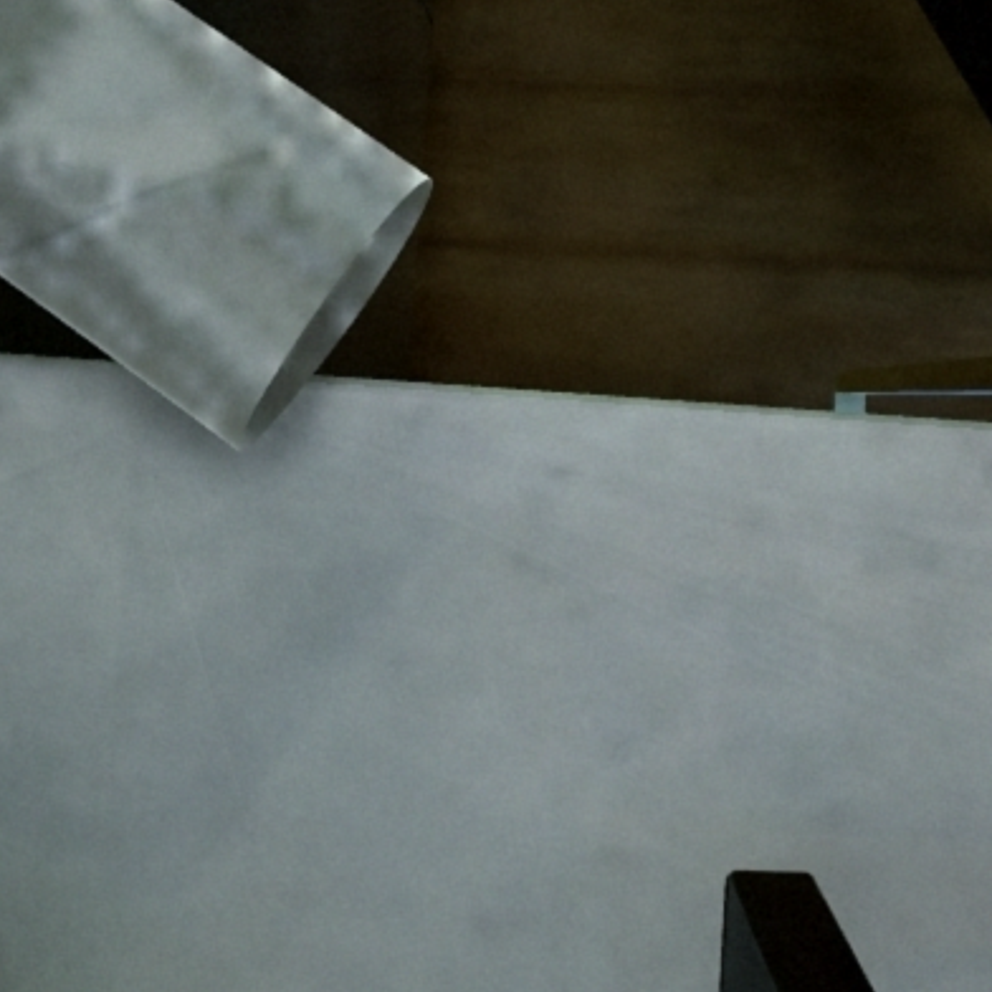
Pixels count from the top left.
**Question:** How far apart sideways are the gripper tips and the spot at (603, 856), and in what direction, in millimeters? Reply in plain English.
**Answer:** For the fingers to line up with the spot at (603, 856), the hand should shift 33mm right.

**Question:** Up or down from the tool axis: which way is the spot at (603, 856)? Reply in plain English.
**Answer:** In the gripper's frame, the vertical direction toward the spot at (603, 856) is down.

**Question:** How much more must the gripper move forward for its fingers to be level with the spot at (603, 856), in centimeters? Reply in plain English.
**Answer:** The remaining forward travel before the fingers are even with the spot at (603, 856) is 8.0cm.

